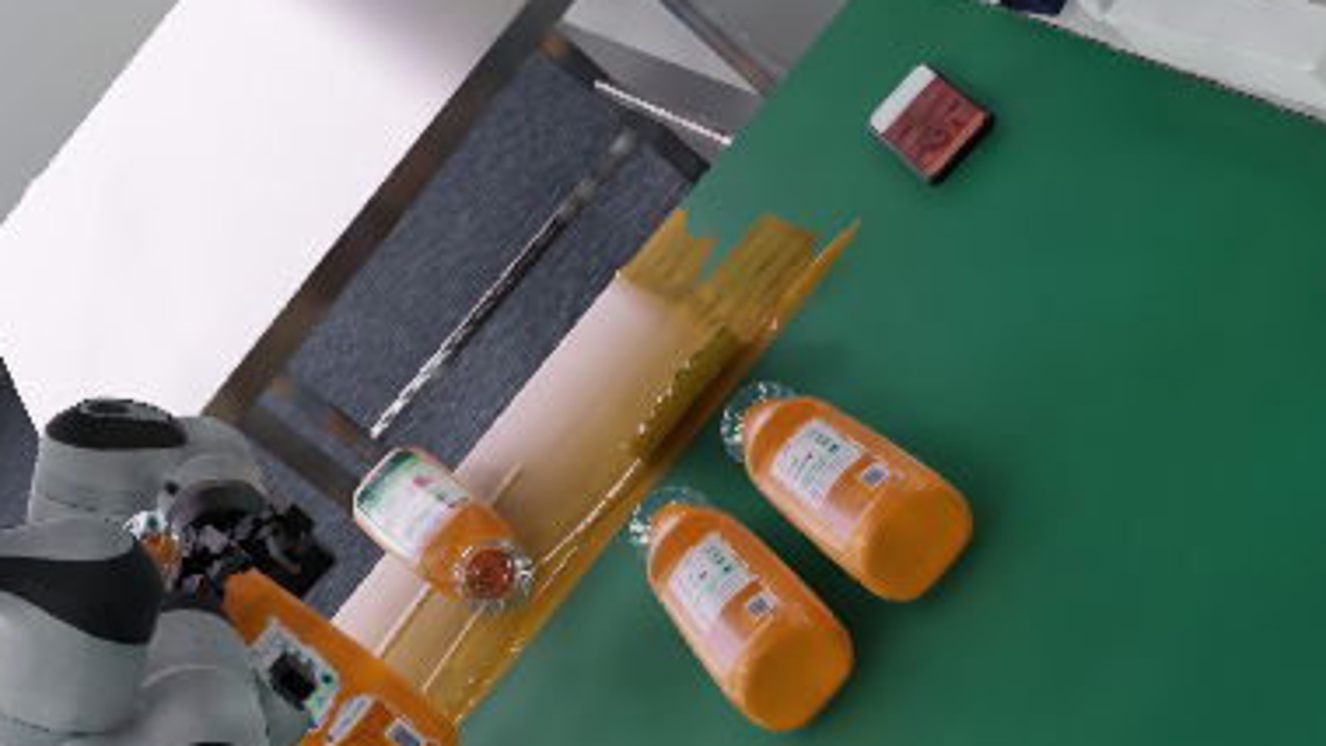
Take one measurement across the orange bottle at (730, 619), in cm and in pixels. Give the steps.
Actual size: about 8.5 cm
Edge pixels: (696, 654), (786, 564)
Size in pixels = sqrt((786 - 696)^2 + (654 - 564)^2) = 127 px
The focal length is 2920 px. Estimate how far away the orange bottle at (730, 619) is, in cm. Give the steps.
Distance = focal length * actual size / size in pixels = 2920 * 8.5 / 127 = 195.4 cm
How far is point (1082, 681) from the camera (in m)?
1.711
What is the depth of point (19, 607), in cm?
171.2
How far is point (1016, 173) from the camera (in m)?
2.124
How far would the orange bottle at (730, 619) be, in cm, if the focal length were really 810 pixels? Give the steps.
Distance = focal length * actual size / size in pixels = 810 * 8.5 / 127 = 54.2 cm
